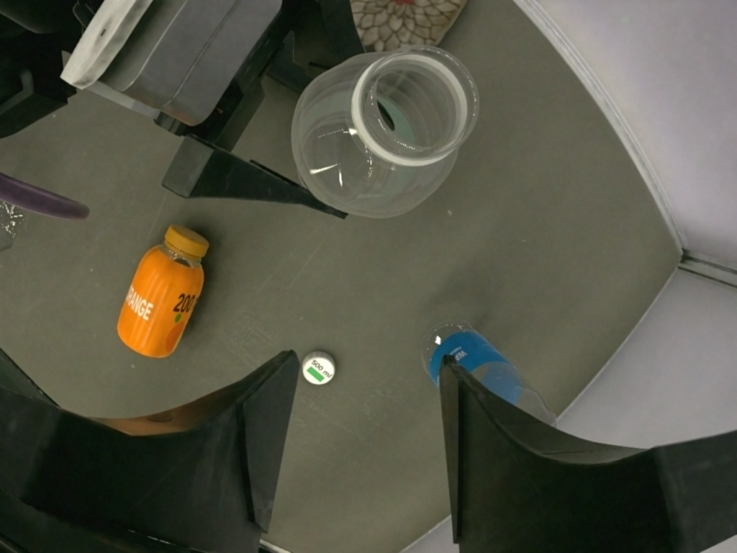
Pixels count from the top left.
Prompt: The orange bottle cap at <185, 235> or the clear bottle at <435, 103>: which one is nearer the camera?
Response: the clear bottle

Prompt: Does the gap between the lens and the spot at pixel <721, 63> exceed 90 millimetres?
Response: yes

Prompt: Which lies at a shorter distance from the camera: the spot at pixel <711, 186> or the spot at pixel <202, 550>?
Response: the spot at pixel <202, 550>

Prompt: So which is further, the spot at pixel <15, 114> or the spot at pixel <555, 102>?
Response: the spot at pixel <555, 102>

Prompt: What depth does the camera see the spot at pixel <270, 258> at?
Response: roughly 349 millimetres

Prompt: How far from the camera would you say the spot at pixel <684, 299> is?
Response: roughly 447 millimetres

